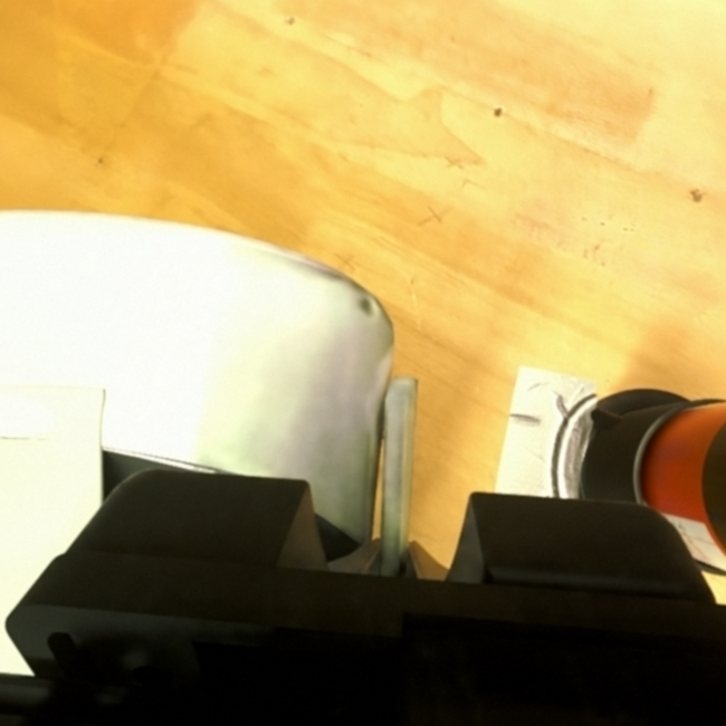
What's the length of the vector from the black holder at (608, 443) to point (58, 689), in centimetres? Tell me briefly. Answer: About 26.2 centimeters, straight-line.
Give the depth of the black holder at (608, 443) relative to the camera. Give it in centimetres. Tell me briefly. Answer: Approximately 24.9 centimeters.
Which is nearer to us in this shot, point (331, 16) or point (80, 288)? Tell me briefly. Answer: Point (80, 288), it seems.
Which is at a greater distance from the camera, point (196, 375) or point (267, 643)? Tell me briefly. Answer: Point (196, 375) is deeper.
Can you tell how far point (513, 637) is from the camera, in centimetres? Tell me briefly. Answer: It's roughly 3.6 centimeters from the lens.
